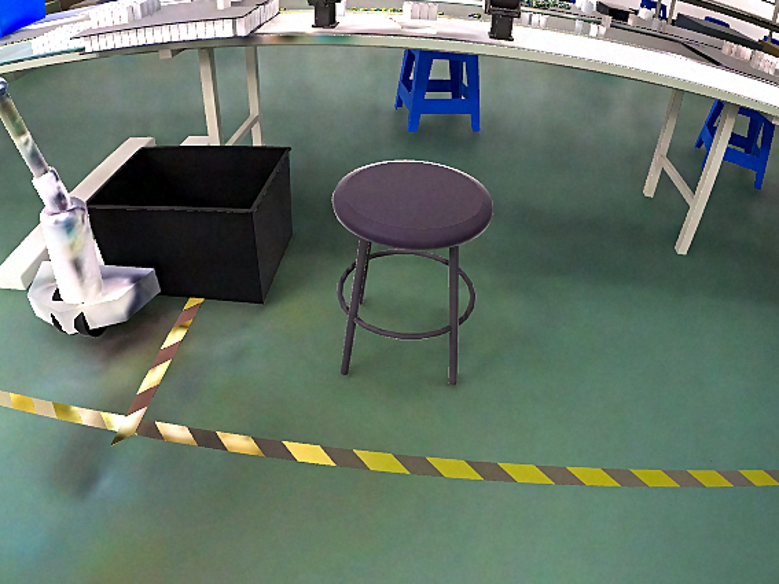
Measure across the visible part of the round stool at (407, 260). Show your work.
Physical size ≈ 43.3 cm
Edges: (400, 339), (416, 161)
Size in pixels = √((416 - 400)² + (339 - 161)²) = 179 px
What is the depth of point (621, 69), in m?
1.16
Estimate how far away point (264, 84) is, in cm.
314.2
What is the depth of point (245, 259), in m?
1.45
